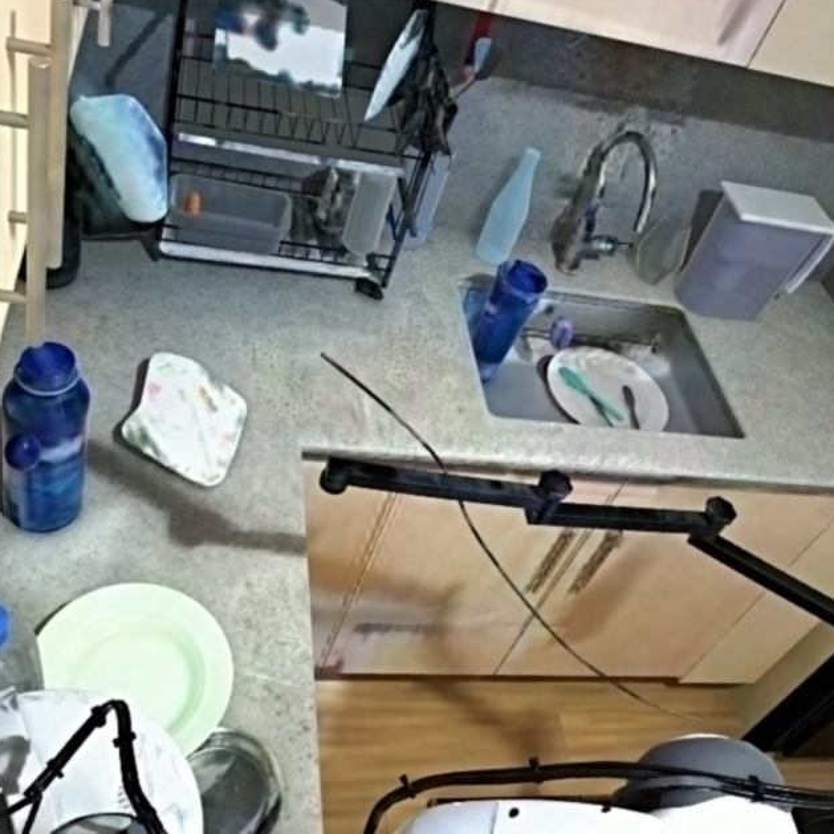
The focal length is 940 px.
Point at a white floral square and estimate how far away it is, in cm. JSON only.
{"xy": [186, 438], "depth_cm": 135.5}
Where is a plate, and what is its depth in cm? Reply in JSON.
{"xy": [393, 78], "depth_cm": 155.6}
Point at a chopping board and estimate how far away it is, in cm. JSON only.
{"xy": [280, 32], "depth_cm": 154.7}
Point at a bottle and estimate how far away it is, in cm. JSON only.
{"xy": [499, 245], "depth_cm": 188.4}
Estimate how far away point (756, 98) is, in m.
1.85
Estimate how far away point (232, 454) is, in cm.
138.2
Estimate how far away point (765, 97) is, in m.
1.85
